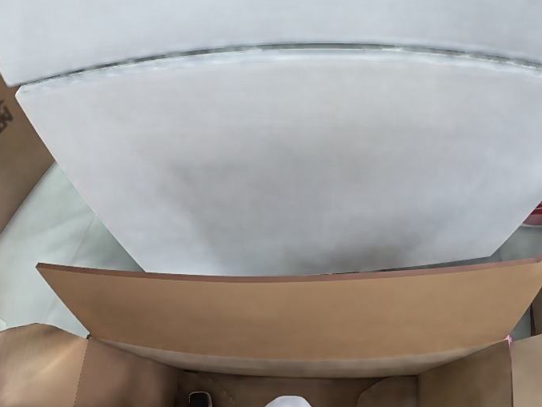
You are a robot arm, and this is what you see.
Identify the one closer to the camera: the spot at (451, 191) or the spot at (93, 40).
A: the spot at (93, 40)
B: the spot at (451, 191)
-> A: the spot at (93, 40)
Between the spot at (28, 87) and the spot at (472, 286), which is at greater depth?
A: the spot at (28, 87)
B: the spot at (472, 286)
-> A: the spot at (28, 87)
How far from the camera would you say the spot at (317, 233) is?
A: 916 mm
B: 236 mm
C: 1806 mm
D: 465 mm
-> B: 236 mm
